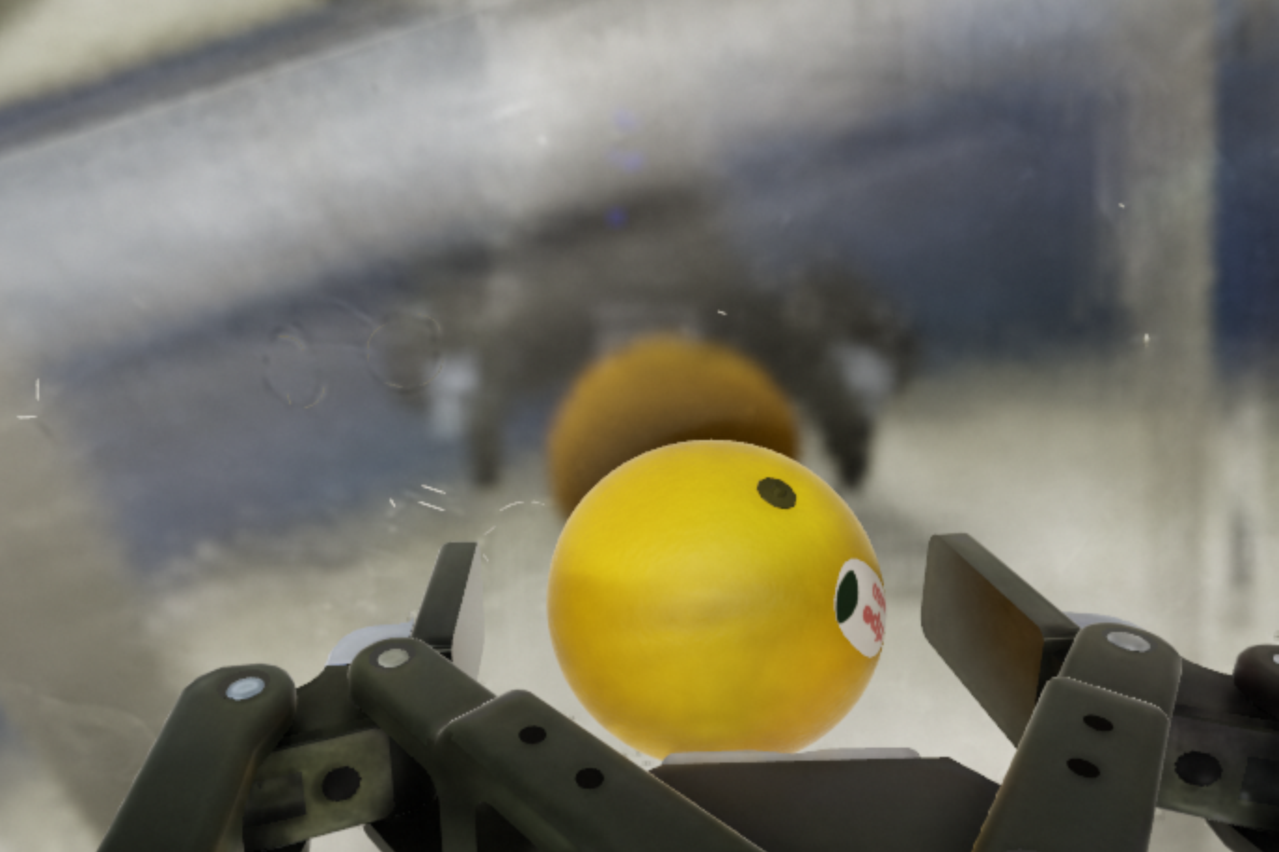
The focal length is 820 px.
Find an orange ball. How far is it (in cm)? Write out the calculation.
Position in the image: (664, 578)
Edges: (546, 607), (883, 588)
Apparent size = √((883 - 546)² + (607 - 588)²) = 338 px
Actual size ≈ 5.8 cm
Distance from the camera = focal length × actual size / apparent size = 820 × 5.8 / 338 = 14.1 cm
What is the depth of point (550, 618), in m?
0.150
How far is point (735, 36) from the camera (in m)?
0.144
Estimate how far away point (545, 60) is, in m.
0.145
